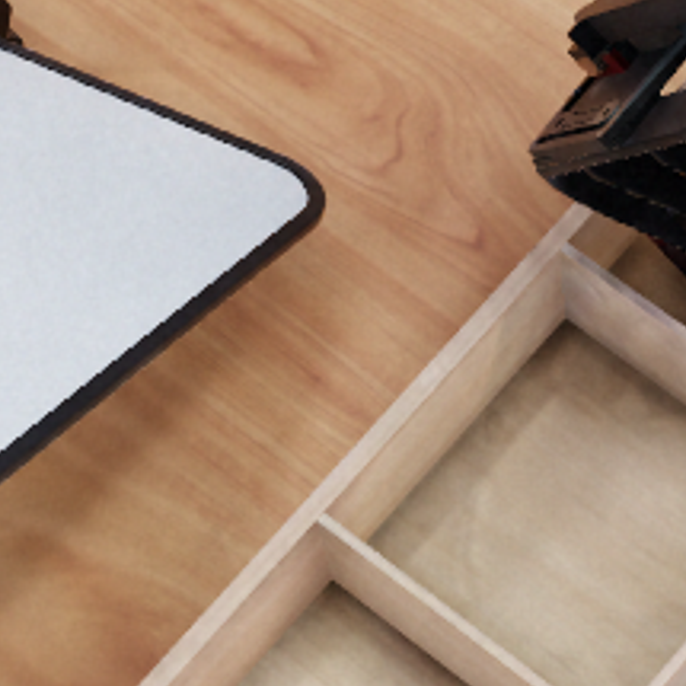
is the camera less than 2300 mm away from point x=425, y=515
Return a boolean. true
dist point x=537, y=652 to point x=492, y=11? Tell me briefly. The segment joining point x=537, y=652 and point x=492, y=11 has a length of 223 mm.
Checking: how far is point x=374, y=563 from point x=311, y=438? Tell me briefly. In the real scene, point x=374, y=563 and point x=311, y=438 are separated by 83 mm, point to point.
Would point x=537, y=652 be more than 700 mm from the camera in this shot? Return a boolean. true
